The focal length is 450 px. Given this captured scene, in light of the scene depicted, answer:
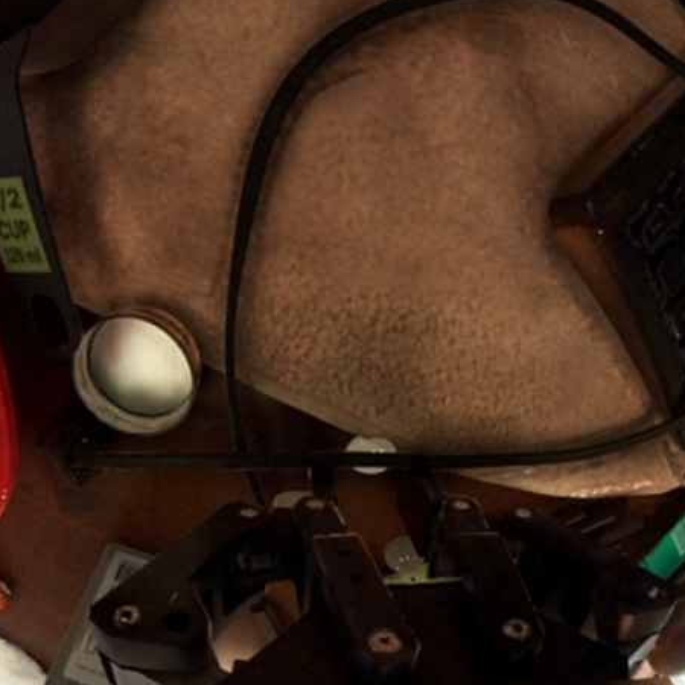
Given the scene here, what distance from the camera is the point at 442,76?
120 mm

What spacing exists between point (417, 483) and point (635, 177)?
0.405 ft

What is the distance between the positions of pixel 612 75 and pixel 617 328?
3.64 inches

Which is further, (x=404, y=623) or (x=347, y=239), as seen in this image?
(x=347, y=239)

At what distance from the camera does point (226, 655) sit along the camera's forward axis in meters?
0.20

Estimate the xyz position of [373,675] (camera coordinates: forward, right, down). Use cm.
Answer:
(5.8, 0.6, 5.2)

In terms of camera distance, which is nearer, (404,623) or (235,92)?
(404,623)

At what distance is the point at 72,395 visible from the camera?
0.489 feet

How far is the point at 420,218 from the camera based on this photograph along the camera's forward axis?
0.444 feet

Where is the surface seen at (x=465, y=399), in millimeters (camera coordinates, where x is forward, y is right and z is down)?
(156, 44, 19)

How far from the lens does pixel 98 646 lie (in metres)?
0.06

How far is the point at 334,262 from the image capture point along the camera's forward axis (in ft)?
0.45

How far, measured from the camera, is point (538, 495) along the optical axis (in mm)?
183

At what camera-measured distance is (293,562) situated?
4.42 inches

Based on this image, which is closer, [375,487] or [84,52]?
[84,52]

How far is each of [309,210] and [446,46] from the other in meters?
0.07

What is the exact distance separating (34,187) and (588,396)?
0.20 m

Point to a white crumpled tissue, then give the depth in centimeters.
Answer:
[20, 679], 18.4 centimeters
